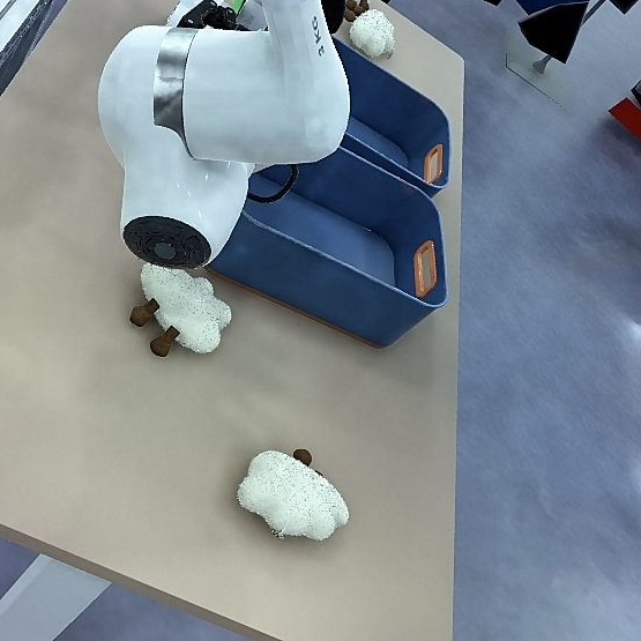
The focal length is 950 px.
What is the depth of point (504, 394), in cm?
274.0
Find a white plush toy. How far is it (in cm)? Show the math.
Pixel: (207, 317)
Endpoints: (141, 306), (226, 325)
Apparent size = √((226 − 141)² + (325 − 306)²) = 87 px
Real size ≈ 8.7 cm
Depth = focal length × real size / apparent size = 950 × 8.7 / 87 = 95.0 cm
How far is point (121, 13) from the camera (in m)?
1.192
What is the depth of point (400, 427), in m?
1.035
